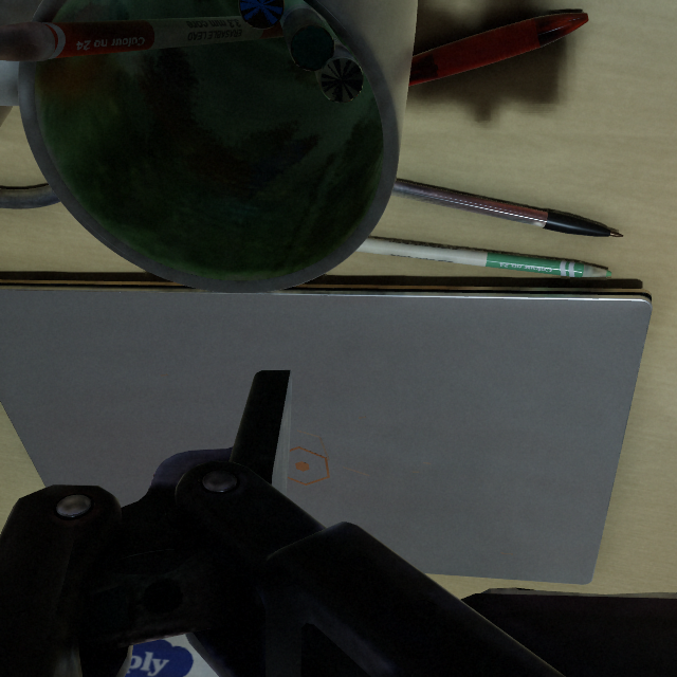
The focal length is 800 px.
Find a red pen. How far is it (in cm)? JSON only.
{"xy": [519, 36], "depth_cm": 29.0}
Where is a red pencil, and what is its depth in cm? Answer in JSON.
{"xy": [47, 37], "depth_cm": 15.6}
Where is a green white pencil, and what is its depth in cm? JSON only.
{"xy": [417, 253], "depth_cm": 36.5}
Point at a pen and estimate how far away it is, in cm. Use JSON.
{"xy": [435, 198], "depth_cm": 34.3}
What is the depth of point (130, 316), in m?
0.400
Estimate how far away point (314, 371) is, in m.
0.408
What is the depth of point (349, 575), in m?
0.087
